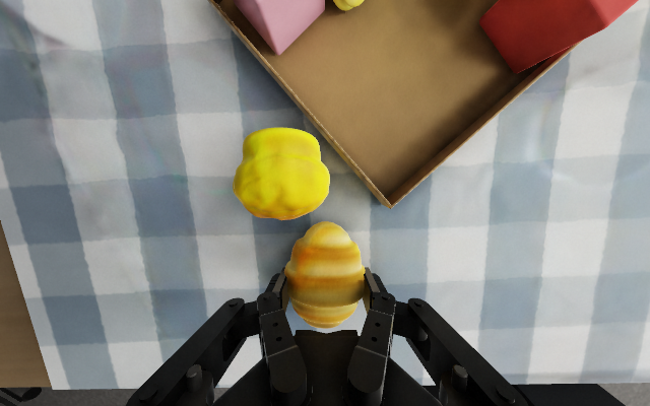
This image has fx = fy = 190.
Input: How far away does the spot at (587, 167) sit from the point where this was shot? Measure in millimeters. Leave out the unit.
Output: 164
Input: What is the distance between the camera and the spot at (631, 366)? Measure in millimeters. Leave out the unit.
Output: 193
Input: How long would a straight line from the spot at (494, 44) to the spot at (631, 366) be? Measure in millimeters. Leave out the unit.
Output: 343
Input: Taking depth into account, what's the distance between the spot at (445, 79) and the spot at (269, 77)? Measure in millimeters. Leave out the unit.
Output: 140
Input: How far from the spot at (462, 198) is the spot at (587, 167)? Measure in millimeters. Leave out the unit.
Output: 107
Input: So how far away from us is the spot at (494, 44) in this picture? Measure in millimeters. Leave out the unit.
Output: 145
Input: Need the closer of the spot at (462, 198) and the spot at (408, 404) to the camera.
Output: spot at (408, 404)
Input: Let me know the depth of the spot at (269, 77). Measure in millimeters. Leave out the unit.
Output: 154
